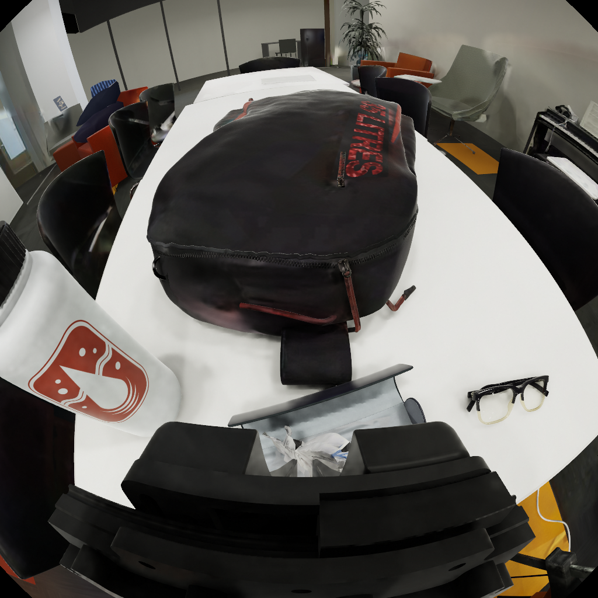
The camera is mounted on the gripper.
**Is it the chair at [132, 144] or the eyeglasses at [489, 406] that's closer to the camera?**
eyeglasses

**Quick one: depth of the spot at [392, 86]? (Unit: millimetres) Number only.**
995

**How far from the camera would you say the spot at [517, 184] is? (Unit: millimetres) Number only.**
577

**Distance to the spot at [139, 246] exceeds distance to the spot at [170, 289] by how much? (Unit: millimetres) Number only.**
163

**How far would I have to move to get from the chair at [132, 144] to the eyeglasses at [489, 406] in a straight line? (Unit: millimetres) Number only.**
1688

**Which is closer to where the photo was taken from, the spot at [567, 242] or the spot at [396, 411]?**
spot at [396, 411]

